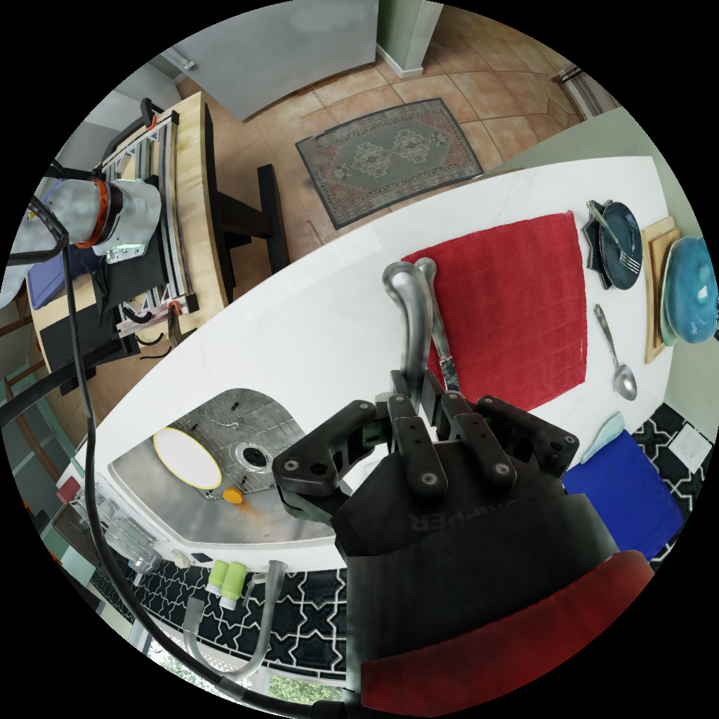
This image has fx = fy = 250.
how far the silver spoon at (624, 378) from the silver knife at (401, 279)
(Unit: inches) 20.4 in
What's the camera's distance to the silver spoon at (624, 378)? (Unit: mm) 290 mm
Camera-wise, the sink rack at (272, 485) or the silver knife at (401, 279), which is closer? the silver knife
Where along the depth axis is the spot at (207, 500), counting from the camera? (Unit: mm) 760 mm
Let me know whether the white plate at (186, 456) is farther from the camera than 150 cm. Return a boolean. false
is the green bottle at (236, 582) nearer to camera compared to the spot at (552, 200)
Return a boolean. false
